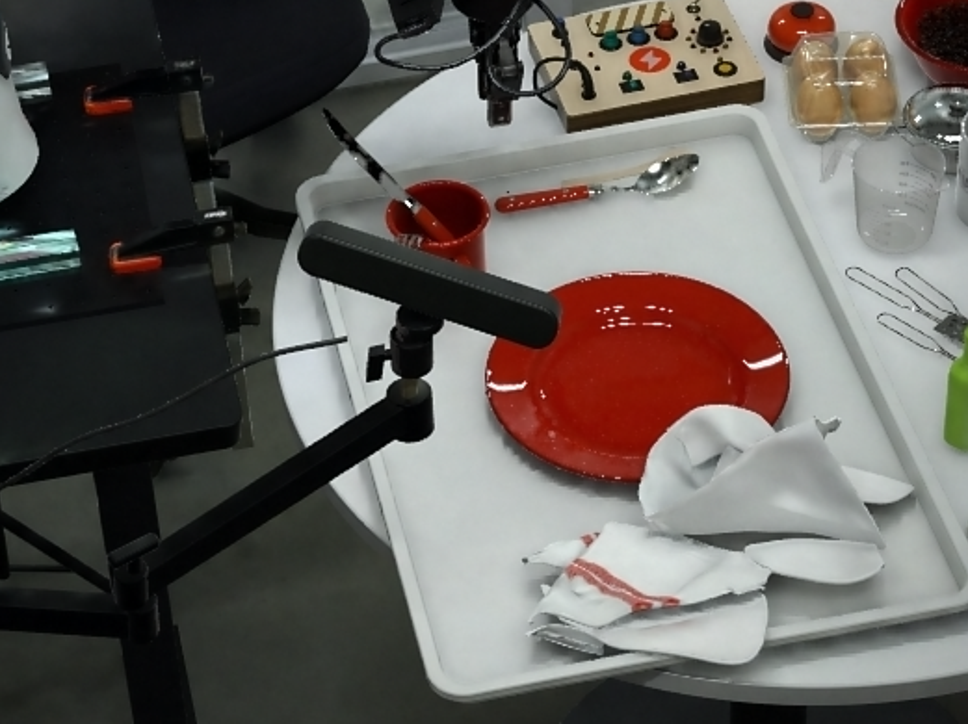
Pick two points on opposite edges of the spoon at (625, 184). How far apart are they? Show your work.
Actual size ≈ 18.1 cm
Edge pixels: (502, 213), (694, 168)
Size in the image = √((694 - 502)² + (213 - 168)²) = 197 px
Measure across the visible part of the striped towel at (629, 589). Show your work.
Actual size ≈ 16.6 cm
Edge pixels: (554, 584), (767, 600)
Size in the image = √((767 - 554)² + (600 - 584)²) = 214 px
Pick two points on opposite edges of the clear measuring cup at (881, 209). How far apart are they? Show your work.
Actual size ≈ 10.7 cm
Edge pixels: (879, 252), (887, 133)
Size in the image = √((887 - 879)² + (252 - 133)²) = 119 px
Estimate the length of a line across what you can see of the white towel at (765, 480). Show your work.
Actual size ≈ 18.2 cm
Edge pixels: (656, 443), (873, 518)
Size in the image = √((873 - 656)² + (518 - 443)²) = 230 px
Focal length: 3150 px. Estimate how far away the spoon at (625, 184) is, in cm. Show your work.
Depth = focal length × actual size / size in the image = 3150 × 18.1 / 197 = 289.4 cm
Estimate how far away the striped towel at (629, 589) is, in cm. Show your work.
Depth = focal length × actual size / size in the image = 3150 × 16.6 / 214 = 244.3 cm
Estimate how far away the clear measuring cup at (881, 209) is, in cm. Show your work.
Depth = focal length × actual size / size in the image = 3150 × 10.7 / 119 = 283.2 cm
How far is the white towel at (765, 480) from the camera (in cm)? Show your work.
Depth = focal length × actual size / size in the image = 3150 × 18.2 / 230 = 249.3 cm
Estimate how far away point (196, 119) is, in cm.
267.1
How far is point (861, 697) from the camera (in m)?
2.450
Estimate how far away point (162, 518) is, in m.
3.653
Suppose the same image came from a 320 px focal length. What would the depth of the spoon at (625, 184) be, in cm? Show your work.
Depth = focal length × actual size / size in the image = 320 × 18.1 / 197 = 29.4 cm
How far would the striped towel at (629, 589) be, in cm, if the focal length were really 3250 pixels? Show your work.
Depth = focal length × actual size / size in the image = 3250 × 16.6 / 214 = 252.1 cm
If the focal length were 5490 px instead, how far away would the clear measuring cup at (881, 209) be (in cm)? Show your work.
Depth = focal length × actual size / size in the image = 5490 × 10.7 / 119 = 493.6 cm
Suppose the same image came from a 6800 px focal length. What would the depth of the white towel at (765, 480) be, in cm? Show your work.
Depth = focal length × actual size / size in the image = 6800 × 18.2 / 230 = 538.1 cm
